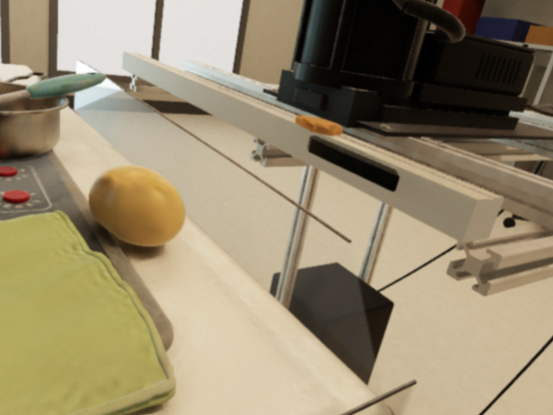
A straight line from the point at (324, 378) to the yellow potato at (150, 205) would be 9.3 centimeters long.
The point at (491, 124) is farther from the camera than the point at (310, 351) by 23.8 centimeters.
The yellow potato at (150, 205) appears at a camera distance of 18.5 centimeters.
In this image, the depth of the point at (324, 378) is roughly 14.9 centimeters.
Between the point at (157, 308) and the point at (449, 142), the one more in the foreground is the point at (157, 308).
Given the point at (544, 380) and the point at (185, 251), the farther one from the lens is the point at (544, 380).
